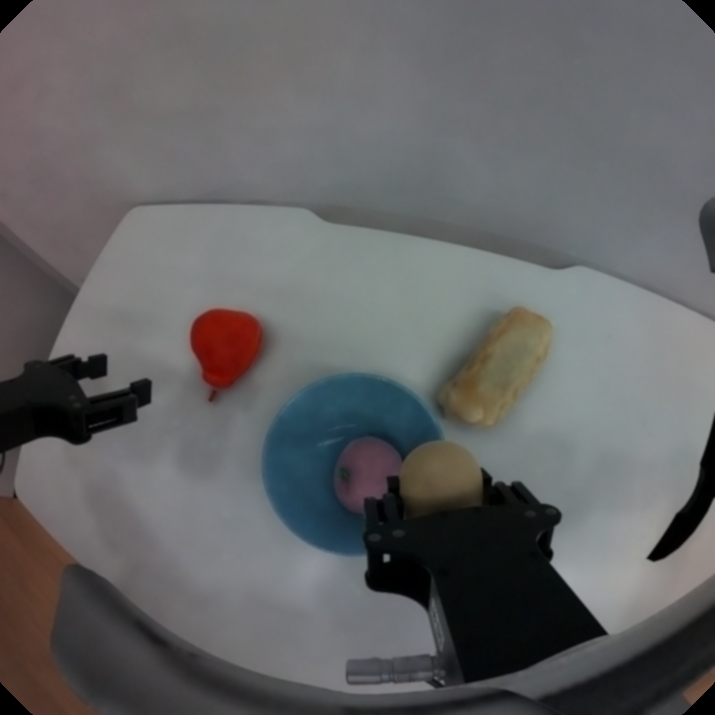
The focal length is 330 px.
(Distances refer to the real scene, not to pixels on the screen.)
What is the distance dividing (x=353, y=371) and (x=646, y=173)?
39.5cm

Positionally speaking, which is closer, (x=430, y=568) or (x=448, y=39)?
(x=430, y=568)

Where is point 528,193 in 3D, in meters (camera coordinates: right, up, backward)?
(0.196, 0.188, -0.314)

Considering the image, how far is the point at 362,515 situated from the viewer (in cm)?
28.8

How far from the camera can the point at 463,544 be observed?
0.110 metres

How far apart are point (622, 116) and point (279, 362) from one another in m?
0.444

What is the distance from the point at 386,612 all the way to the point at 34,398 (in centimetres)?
34.6

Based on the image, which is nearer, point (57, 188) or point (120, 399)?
point (120, 399)

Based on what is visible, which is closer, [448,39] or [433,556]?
[433,556]

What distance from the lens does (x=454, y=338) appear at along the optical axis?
0.360 metres

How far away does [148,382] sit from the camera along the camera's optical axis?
0.694 ft

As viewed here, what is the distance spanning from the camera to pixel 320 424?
317mm

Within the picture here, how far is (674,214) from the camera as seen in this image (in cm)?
23.4

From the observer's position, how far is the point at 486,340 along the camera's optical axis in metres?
0.318

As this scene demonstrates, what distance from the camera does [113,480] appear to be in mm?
331

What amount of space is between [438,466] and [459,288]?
270 millimetres

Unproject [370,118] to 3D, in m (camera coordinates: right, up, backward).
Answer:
(0.014, 0.250, -0.286)
